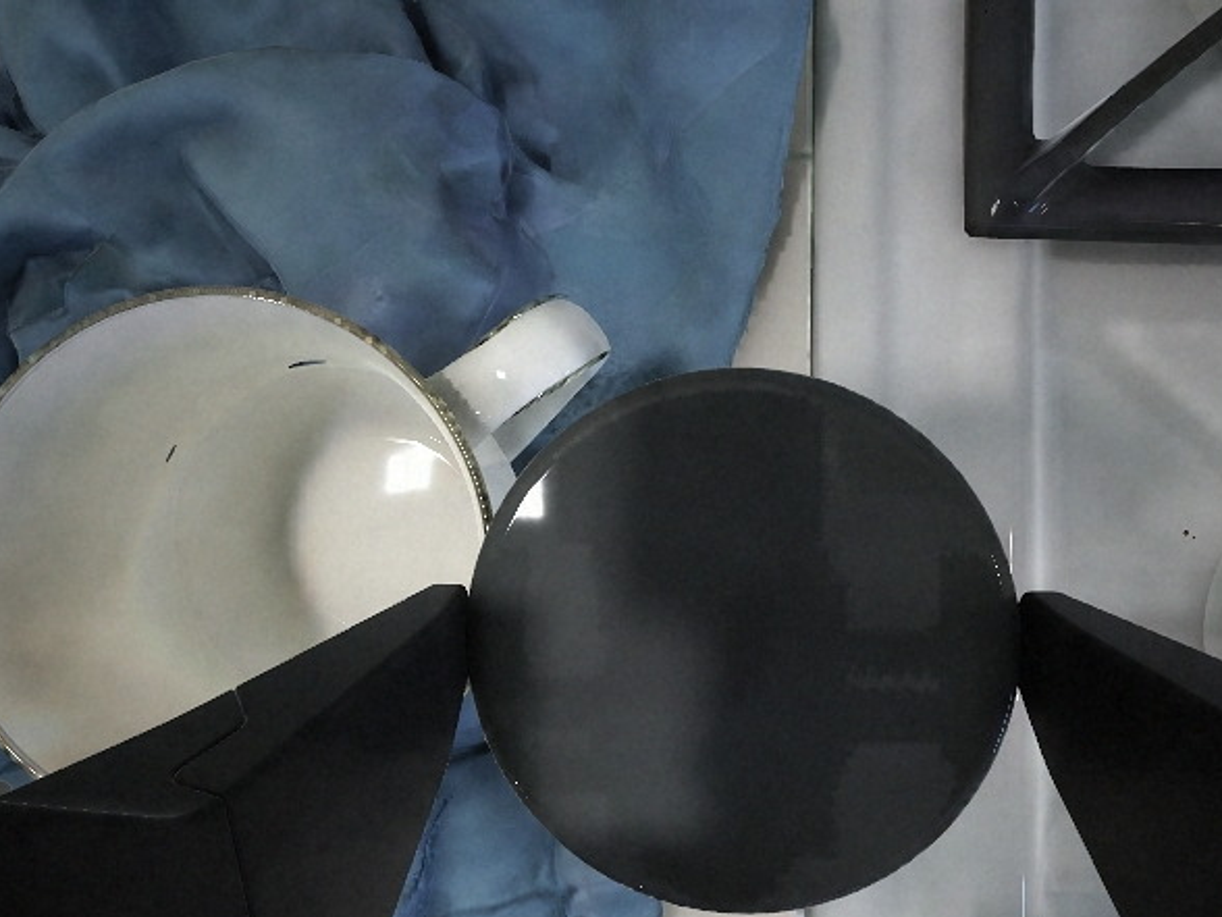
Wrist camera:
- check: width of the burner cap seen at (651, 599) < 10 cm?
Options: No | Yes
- Yes
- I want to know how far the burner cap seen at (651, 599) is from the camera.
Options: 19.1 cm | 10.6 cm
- 10.6 cm
